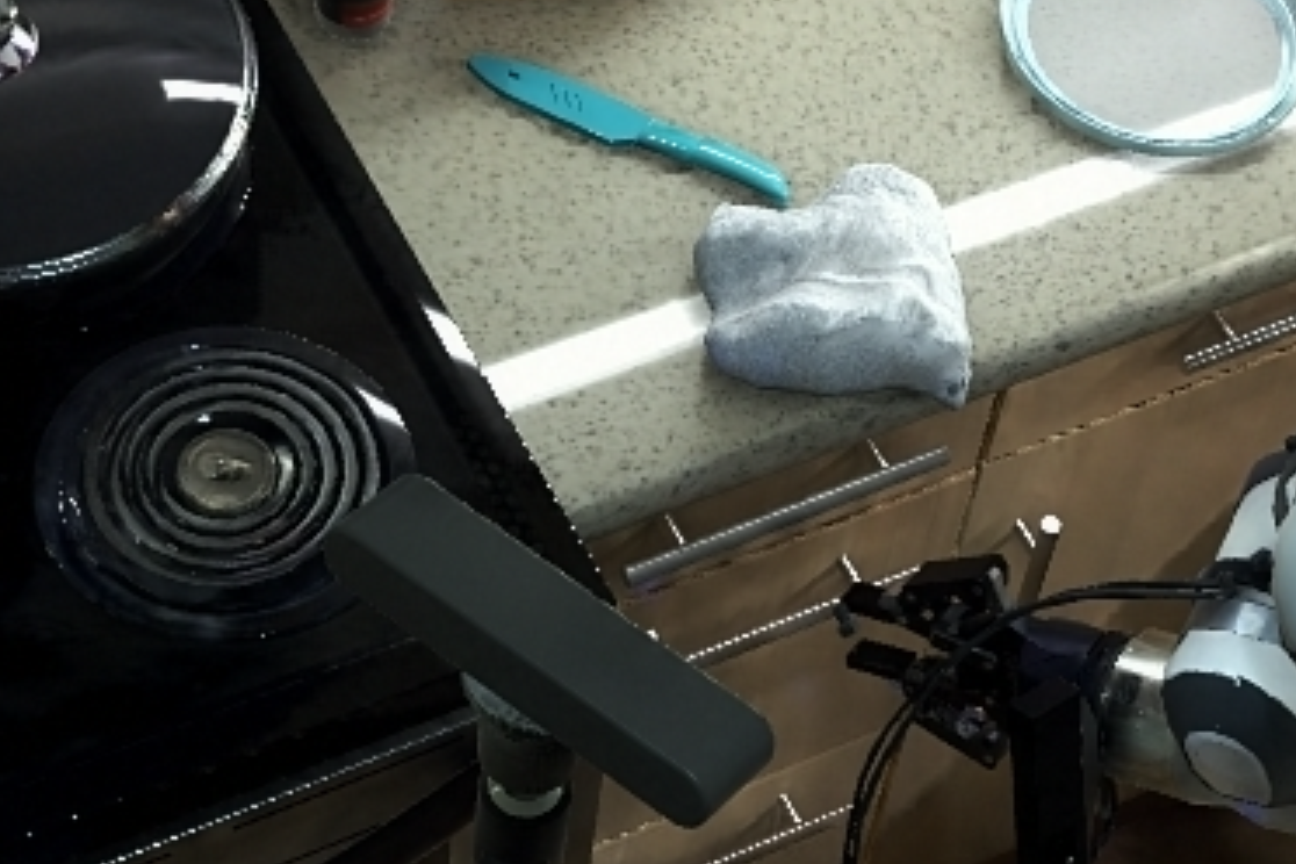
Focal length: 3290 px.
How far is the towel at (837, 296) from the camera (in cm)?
176.4
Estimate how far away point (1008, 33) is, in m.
1.92
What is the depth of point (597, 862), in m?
2.14
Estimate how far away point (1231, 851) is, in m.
2.64
